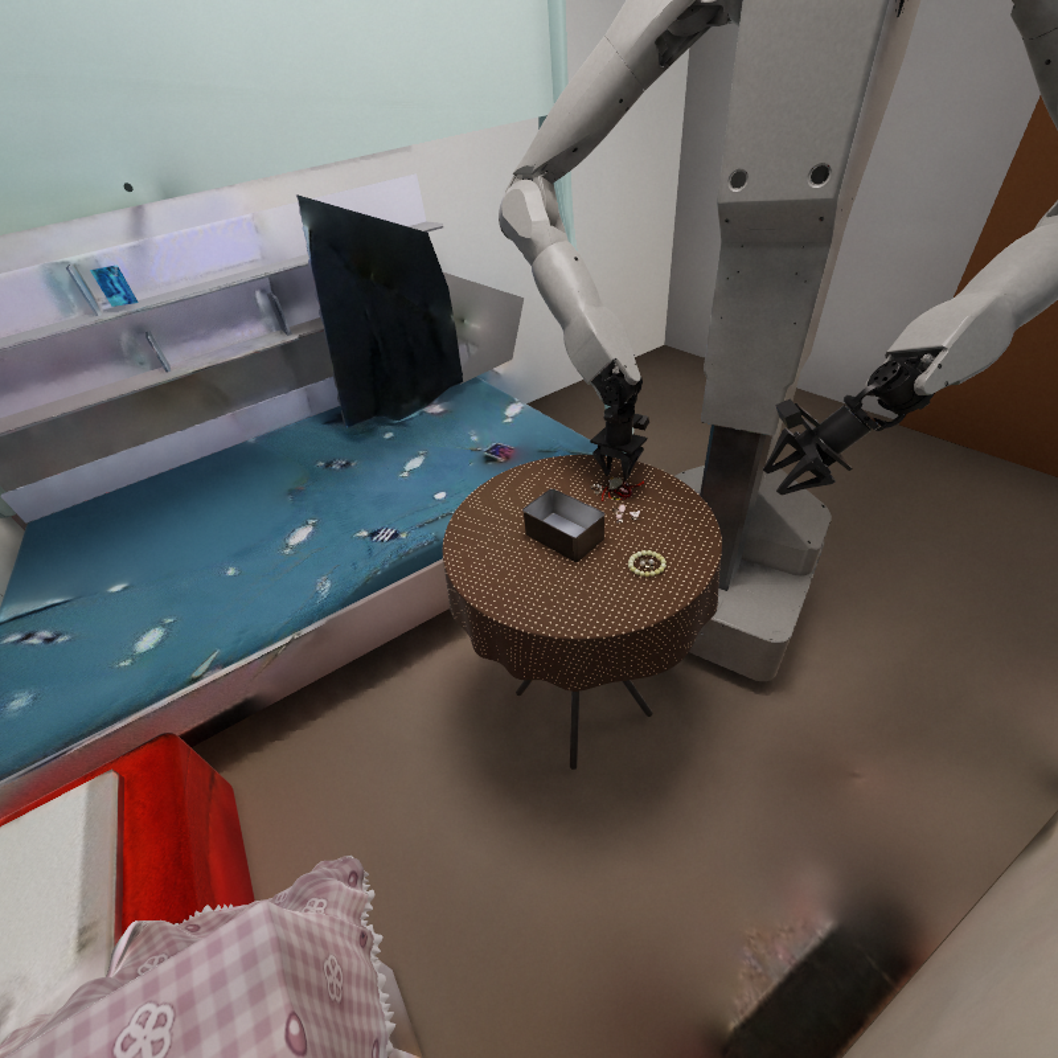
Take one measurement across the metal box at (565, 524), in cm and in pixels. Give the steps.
Physical size ~ 16.9 cm
Endpoints: (530, 504), (599, 543)
Apparent size = sqrt((599 - 530)**2 + (543 - 504)**2) = 79 px
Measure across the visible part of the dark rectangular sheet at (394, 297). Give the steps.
Physical size ~ 51.1 cm
Endpoints: (318, 313), (448, 286)
Apparent size = sqrt((448 - 318)**2 + (313 - 286)**2) = 133 px
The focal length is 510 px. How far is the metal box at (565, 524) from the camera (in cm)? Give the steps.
Depth = focal length * physical size / apparent size = 510 * 16.9 / 79 = 109.1 cm
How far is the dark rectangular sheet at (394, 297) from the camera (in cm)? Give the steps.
Depth = focal length * physical size / apparent size = 510 * 51.1 / 133 = 195.9 cm
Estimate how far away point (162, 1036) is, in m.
0.467
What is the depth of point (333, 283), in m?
1.787
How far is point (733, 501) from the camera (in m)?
1.313
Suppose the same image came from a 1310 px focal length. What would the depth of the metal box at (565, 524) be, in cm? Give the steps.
Depth = focal length * physical size / apparent size = 1310 * 16.9 / 79 = 280.2 cm
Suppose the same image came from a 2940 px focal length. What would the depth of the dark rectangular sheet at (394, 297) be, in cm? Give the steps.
Depth = focal length * physical size / apparent size = 2940 * 51.1 / 133 = 1129.6 cm
